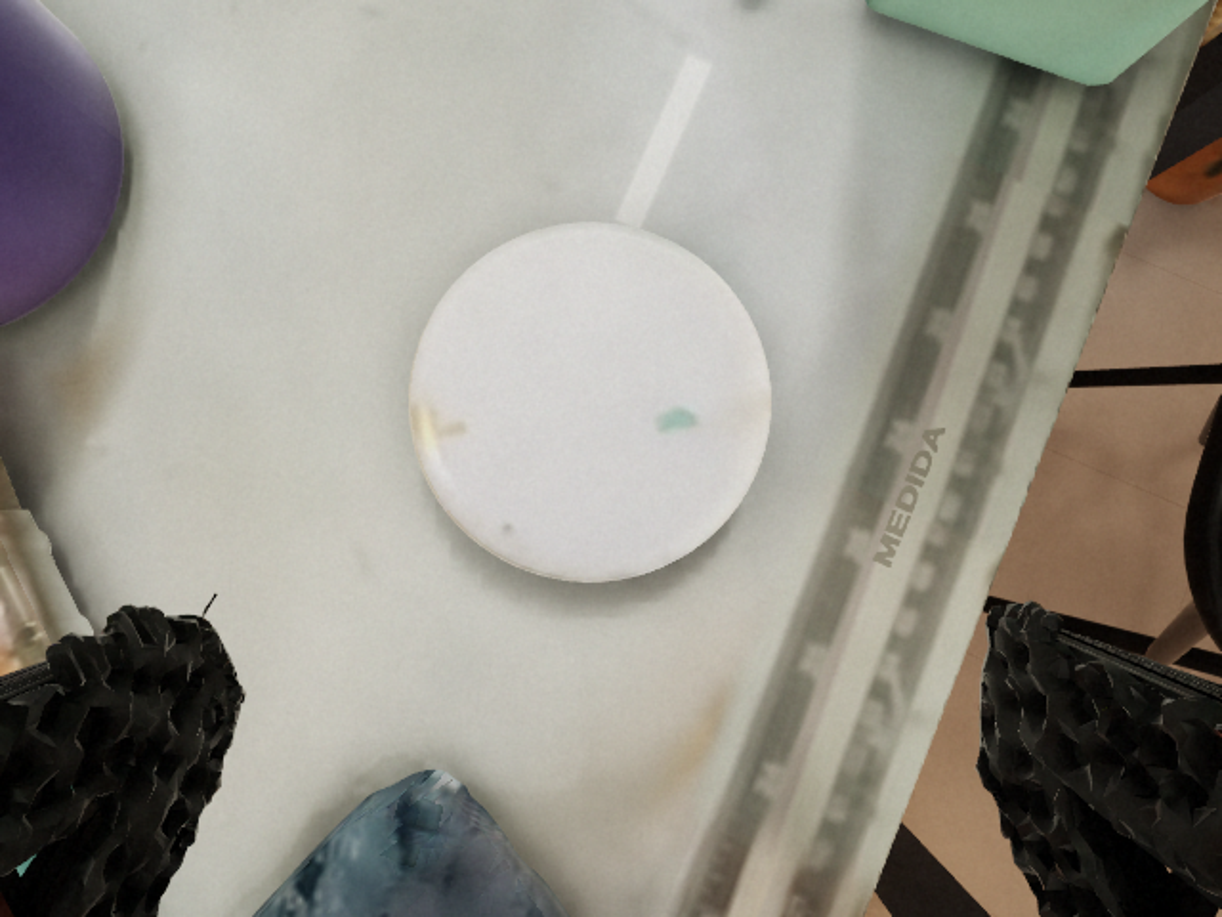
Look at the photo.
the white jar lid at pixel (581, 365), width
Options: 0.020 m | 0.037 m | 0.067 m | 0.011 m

0.067 m

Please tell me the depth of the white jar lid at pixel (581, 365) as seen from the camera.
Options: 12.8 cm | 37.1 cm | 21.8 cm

12.8 cm

